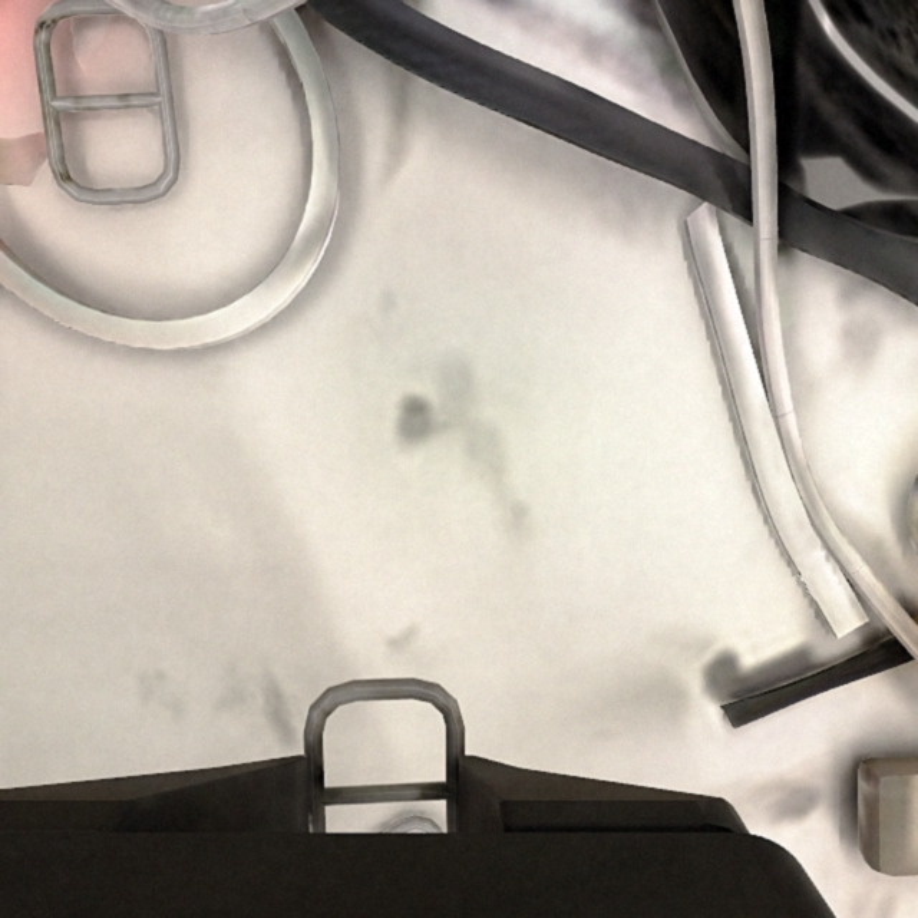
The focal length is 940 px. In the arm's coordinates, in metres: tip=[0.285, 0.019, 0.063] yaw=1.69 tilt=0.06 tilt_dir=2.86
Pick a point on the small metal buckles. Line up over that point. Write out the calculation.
Small metal buckles: pixel (162, 95)
Spot straight below the gripper: (399, 701)
Gap right in the image ≈ -0.045 m
Gap up in the image ≈ 0.119 m
Image right, in the arm's axes = (cos(yaw), sin(yaw)) = (cos(1.69), sin(1.69)) = (-0.119, 0.993)
Image up, in the arm's axes = (-sin(yaw), cos(yaw)) = (-0.993, -0.119)
Move = gap right * image right + gap up * image up = -0.045 * (-0.119, 0.993) + 0.119 * (-0.993, -0.119) = (-0.113, -0.059) m
New position = tip + move = (0.285, 0.019) + (-0.113, -0.059) = (0.172, -0.040) m
Distance to move = sqrt((-0.113)^2 + (-0.059)^2) = 0.127 m
Lined up before the move (within 0.02 m)? 0.127 >= 0.02, so no
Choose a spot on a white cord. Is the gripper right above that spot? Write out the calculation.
White cord: pixel (854, 565)
Spot straight below the gripper: (399, 701)
Gap right in the image ≈ 0.089 m
Gap up in the image ≈ 0.030 m
Image right, in the arm's axes = (cos(yaw), sin(yaw)) = (cos(1.69), sin(1.69)) = (-0.119, 0.993)
Image up, in the arm's axes = (-sin(yaw), cos(yaw)) = (-0.993, -0.119)
Move = gap right * image right + gap up * image up = 0.089 * (-0.119, 0.993) + 0.030 * (-0.993, -0.119) = (-0.040, 0.085) m
New position = tip + move = (0.285, 0.019) + (-0.040, 0.085) = (0.245, 0.104) m
Distance to move = sqrt((-0.040)^2 + 0.085^2) = 0.094 m
Lined up (within 0.02 m)? 0.094 >= 0.02, so no
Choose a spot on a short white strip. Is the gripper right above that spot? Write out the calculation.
Short white strip: pixel (725, 301)
Spot straight below the gripper: (399, 701)
Gap right in the image ≈ 0.064 m
Gap up in the image ≈ 0.081 m
Image right, in the arm's axes = (cos(yaw), sin(yaw)) = (cos(1.69), sin(1.69)) = (-0.119, 0.993)
Image up, in the arm's axes = (-sin(yaw), cos(yaw)) = (-0.993, -0.119)
Move = gap right * image right + gap up * image up = 0.064 * (-0.119, 0.993) + 0.081 * (-0.993, -0.119) = (-0.088, 0.054) m
New position = tip + move = (0.285, 0.019) + (-0.088, 0.054) = (0.197, 0.073) m
Distance to move = sqrt((-0.088)^2 + 0.054^2) = 0.103 m
Lined up (within 0.02 m)? 0.103 >= 0.02, so no
